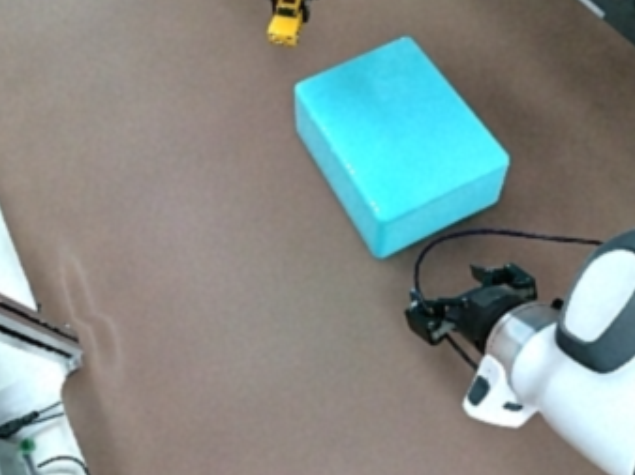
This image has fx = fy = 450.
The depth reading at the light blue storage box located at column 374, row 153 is 28.4 inches.
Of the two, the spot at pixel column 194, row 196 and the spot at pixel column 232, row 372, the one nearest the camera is the spot at pixel column 232, row 372.
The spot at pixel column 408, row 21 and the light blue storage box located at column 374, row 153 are 17.0 inches apart.
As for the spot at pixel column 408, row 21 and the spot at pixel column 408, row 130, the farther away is the spot at pixel column 408, row 21.
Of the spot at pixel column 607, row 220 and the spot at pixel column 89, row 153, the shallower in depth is the spot at pixel column 607, row 220.
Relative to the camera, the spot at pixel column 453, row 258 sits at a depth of 28.9 inches.
